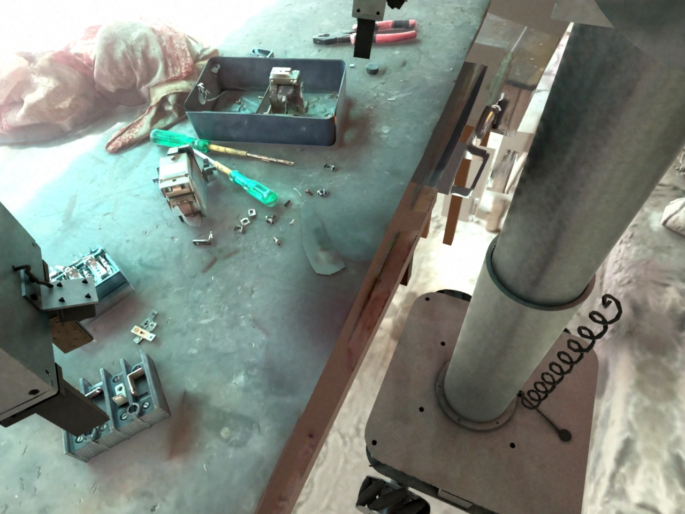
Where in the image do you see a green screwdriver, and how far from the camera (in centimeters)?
(174, 141), 68.0 centimeters

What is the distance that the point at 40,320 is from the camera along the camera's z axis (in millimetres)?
303

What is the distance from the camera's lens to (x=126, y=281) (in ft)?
1.74

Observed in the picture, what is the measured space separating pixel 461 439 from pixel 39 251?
0.98 m

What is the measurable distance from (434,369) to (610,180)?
812mm

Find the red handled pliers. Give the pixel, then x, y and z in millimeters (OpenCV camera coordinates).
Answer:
(333,37), at (-16, -400, 831)

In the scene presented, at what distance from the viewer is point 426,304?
128.4 cm

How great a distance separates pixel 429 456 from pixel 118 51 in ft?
3.35

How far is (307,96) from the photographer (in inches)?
29.38

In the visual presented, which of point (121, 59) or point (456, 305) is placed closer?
point (121, 59)

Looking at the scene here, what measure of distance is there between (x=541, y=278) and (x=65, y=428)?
1.790ft

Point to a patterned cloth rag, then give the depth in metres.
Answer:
(141, 47), 0.734 metres

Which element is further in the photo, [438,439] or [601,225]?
[438,439]

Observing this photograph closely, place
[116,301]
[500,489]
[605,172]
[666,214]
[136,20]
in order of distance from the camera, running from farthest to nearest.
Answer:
[666,214]
[500,489]
[136,20]
[116,301]
[605,172]

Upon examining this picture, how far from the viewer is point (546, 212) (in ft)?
1.71

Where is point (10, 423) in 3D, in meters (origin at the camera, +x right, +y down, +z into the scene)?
(-0.206, 0.103, 0.283)

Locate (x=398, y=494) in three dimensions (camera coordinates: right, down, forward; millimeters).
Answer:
(135, 573, 1101)

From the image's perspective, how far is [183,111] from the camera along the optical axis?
73.4 centimetres

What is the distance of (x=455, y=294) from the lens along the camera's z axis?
4.729 ft

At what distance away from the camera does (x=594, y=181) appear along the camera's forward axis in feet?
1.49
